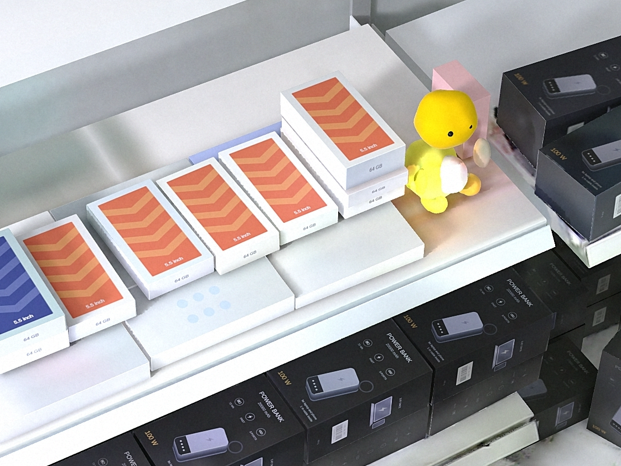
Q: how much further is the surface at 366,14 than the surface at 69,267 from the cam
A: 0.43m
Q: dist the phone box @ 18,318 to the black box @ 601,199?
A: 0.69m
Q: Distance from the surface at 69,267 to the surface at 253,267?
A: 0.21m
Q: From where this photo was taken, how far away is the black box @ 601,199?
A: 2.14m
Q: Find the depth of the phone box @ 18,318.
A: 1.94m
Q: is the surface at 522,358 closer than 5.5m to the camera
Return a boolean.
A: True
Q: In this image, is the surface at 286,286 over 3m away from the camera? Return a boolean.
A: False
